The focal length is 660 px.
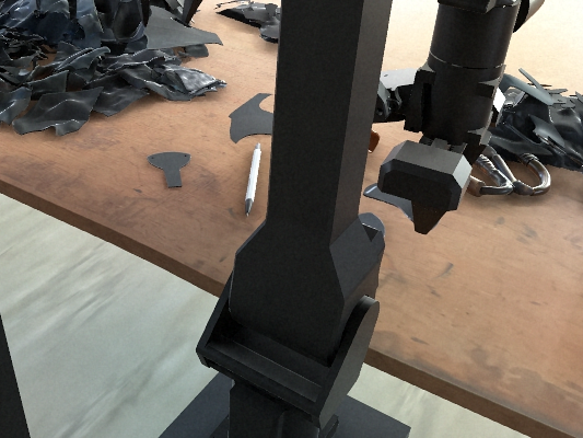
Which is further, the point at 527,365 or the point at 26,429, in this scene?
the point at 26,429

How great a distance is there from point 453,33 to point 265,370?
280mm

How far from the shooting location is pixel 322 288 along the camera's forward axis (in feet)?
1.131

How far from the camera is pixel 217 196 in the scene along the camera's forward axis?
68.4cm

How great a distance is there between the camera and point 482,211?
0.698 metres

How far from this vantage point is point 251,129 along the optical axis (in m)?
0.806

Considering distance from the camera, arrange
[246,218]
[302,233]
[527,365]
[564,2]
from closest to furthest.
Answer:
[302,233]
[527,365]
[246,218]
[564,2]

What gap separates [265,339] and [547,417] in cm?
22.4

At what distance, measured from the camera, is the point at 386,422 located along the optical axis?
0.471 meters

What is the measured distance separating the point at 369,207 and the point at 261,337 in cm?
30.5

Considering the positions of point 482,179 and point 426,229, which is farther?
point 482,179

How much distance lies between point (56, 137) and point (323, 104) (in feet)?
1.784

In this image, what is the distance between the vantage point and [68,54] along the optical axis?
0.938 metres

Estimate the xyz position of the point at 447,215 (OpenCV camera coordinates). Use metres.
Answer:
(0.161, -0.004, 0.688)

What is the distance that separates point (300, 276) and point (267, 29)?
2.637 feet

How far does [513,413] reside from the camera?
1.597 feet

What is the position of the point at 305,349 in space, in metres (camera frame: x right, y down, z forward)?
(0.008, 0.072, 0.366)

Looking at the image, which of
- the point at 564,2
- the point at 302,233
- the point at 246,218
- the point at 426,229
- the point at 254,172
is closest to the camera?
the point at 302,233

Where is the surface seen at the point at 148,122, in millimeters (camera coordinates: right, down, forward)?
(-175, -118, 805)

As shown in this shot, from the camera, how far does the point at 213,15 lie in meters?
1.136

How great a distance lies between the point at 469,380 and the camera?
50.6 centimetres

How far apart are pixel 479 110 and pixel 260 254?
0.813ft

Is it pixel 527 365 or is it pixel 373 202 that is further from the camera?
pixel 373 202
